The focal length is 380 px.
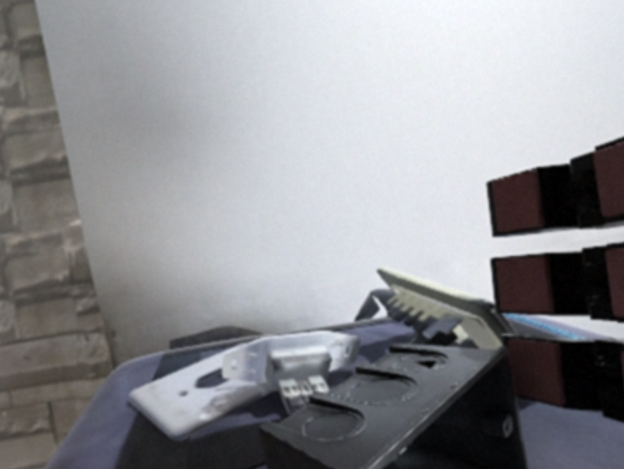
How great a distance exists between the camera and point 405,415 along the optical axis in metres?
0.131

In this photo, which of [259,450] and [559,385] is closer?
[559,385]

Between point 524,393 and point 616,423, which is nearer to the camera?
point 524,393

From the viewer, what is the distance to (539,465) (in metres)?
0.193

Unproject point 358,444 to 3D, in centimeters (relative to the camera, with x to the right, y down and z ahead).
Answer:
(1.0, 6.3, 11.7)

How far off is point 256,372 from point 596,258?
0.188 meters

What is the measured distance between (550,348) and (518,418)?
0.031 meters

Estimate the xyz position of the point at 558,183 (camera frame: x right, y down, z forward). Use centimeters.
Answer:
(9.1, -2.0, 18.5)

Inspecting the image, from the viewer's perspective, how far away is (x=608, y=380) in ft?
0.564

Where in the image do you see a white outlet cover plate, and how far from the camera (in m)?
(170, 399), 0.246 m

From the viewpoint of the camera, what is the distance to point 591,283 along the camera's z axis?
18.1 centimetres

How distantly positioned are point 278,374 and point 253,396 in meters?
0.028

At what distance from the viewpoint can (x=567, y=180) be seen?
18.5 cm

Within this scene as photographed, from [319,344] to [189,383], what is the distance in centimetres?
10.3

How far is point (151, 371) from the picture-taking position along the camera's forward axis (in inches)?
12.02

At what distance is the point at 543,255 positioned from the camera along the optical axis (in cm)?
18.8

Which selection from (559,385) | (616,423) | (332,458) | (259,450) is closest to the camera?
(332,458)

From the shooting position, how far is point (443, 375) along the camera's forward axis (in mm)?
157

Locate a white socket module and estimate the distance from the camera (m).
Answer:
[283,360], 0.246 m
